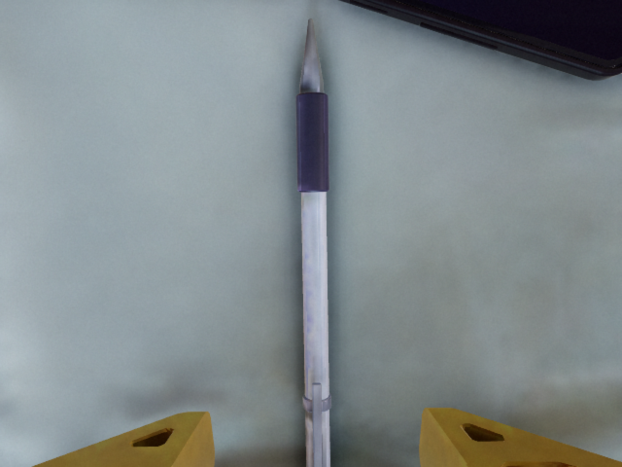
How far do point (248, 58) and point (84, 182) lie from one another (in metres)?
0.066

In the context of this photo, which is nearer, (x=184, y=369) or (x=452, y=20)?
(x=452, y=20)

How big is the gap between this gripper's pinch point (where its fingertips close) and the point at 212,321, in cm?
7.3

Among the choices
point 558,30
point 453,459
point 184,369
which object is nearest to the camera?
point 453,459

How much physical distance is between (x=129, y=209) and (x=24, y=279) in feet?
0.140

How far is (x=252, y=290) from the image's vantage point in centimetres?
15.4

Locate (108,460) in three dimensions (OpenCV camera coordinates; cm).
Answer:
(-3.0, 3.3, 6.9)

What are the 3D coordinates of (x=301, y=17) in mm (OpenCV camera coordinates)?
(-3, -67, 145)

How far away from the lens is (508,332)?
153 millimetres

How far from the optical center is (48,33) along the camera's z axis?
0.485 feet

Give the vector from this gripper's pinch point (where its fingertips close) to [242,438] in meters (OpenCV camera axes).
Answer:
(-0.024, 0.032, 0.070)

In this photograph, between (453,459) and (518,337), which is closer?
(453,459)

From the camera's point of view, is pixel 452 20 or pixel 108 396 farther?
pixel 108 396

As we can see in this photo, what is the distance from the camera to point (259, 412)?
0.158m

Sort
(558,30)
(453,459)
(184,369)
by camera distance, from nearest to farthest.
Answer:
(453,459)
(558,30)
(184,369)

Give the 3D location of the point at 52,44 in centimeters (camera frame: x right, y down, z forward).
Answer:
(-8.1, -5.9, 14.8)

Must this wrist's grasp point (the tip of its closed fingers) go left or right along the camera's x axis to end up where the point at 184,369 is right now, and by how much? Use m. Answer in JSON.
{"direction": "left", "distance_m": 0.043}

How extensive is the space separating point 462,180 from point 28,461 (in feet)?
0.571

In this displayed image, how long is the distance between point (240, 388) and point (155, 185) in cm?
7.3

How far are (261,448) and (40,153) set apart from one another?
0.399 feet

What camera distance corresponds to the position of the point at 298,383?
6.06 inches

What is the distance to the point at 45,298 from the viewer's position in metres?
0.156

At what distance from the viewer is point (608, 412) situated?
15.2 cm

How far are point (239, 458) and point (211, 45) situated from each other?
0.447 feet

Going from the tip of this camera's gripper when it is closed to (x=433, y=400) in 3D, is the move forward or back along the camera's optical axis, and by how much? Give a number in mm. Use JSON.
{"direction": "forward", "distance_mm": 63}

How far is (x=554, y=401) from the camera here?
154mm

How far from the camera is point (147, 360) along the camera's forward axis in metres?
0.157
